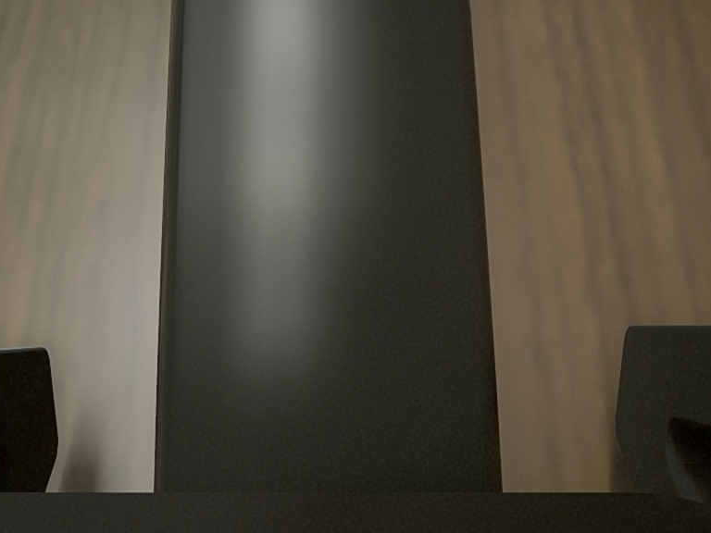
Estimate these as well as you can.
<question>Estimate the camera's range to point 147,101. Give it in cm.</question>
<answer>~13.5 cm.</answer>
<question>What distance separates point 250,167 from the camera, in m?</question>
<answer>~0.076 m.</answer>
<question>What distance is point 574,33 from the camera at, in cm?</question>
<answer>~14.2 cm.</answer>
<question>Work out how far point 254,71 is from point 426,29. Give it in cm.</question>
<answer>~1.7 cm.</answer>
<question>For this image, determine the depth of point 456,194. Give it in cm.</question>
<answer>~7.6 cm.</answer>
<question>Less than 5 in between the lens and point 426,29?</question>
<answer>Yes.</answer>
